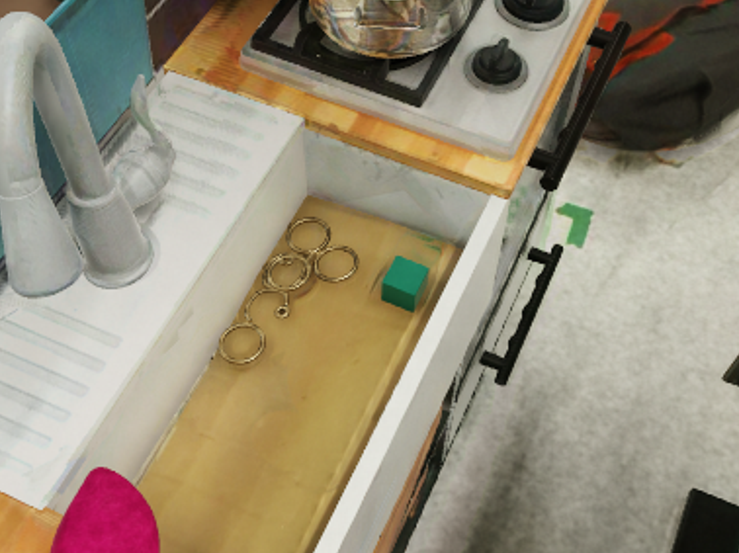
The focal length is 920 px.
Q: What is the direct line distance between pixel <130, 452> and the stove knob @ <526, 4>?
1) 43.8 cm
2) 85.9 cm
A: 1
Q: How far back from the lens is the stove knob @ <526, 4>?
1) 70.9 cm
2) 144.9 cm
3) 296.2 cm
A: 1
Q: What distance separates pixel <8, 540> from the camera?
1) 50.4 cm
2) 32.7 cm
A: 1
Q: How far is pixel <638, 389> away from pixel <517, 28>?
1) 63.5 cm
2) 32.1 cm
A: 1
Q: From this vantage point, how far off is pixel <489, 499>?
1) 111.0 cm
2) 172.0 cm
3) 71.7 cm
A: 1
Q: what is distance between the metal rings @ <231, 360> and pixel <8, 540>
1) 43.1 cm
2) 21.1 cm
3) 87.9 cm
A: 2
